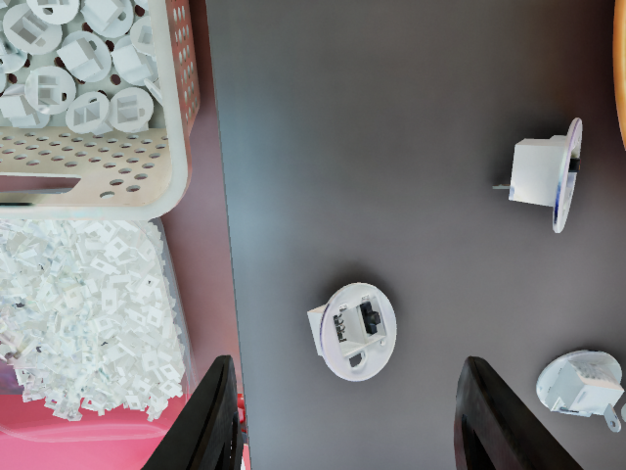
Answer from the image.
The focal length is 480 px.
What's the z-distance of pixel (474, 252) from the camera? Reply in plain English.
The camera is separated from pixel (474, 252) by 0.17 m.
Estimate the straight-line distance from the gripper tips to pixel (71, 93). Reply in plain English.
From the end effector fingertips to pixel (71, 93) it is 0.32 m.
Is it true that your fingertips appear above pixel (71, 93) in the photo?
No.
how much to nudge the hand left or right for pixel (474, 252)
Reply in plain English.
Lining my fingers up with pixel (474, 252) takes a sideways move of 0.05 m to the right.
